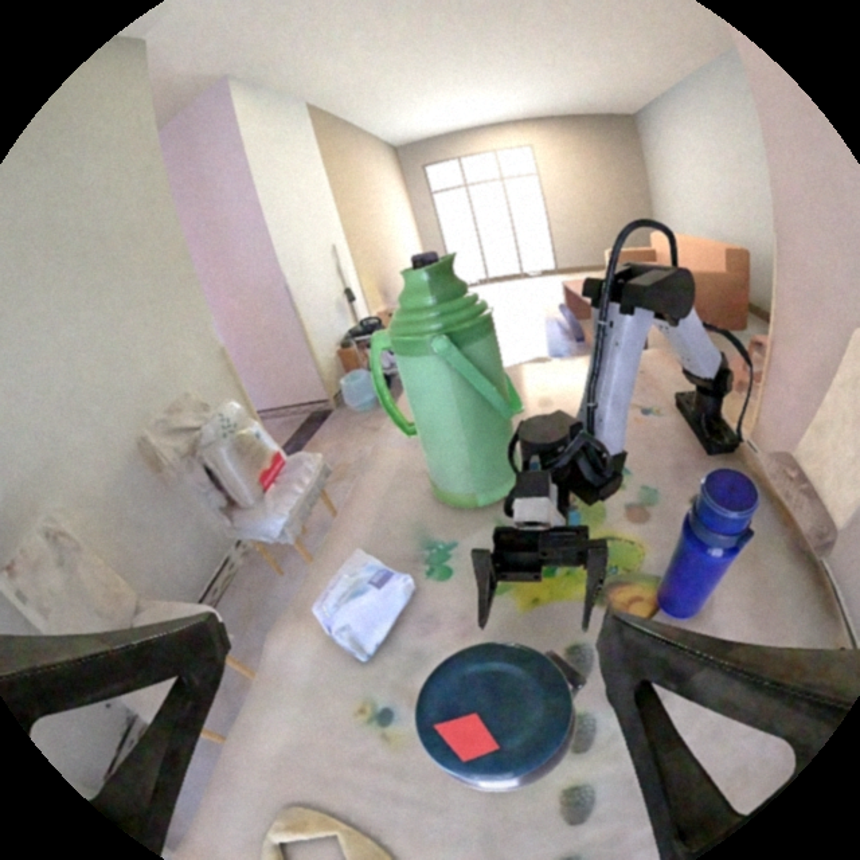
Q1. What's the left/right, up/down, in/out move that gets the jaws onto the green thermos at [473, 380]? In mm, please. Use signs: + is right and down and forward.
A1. [61, -66, 384]

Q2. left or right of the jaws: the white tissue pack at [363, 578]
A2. left

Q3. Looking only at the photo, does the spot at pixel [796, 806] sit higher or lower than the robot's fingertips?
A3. lower

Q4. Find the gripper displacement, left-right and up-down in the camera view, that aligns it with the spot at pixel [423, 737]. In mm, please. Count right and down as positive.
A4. [2, 87]

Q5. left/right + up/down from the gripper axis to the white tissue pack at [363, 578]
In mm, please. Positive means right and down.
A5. [-80, 181]

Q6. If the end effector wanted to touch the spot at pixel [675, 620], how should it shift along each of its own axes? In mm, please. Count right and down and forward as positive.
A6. [297, 203, 208]

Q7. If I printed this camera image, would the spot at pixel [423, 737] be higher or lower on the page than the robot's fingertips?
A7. lower

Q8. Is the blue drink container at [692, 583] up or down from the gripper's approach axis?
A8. down

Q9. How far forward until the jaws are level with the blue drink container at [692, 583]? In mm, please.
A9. 181

